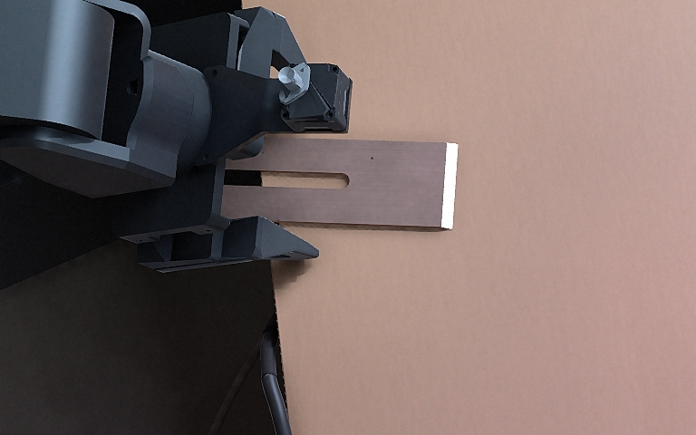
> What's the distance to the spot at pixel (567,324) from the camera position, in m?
Approx. 1.25 m.
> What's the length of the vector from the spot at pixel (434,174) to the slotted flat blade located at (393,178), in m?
Approx. 0.02 m.
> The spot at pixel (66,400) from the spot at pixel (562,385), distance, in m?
Approx. 0.92 m.
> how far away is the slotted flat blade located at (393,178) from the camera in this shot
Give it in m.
Approx. 1.28 m.
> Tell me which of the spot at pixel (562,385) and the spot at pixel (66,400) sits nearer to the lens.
The spot at pixel (562,385).
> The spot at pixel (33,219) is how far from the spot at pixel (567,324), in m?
Approx. 0.81 m.
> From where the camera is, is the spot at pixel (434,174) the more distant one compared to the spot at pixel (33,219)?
No.
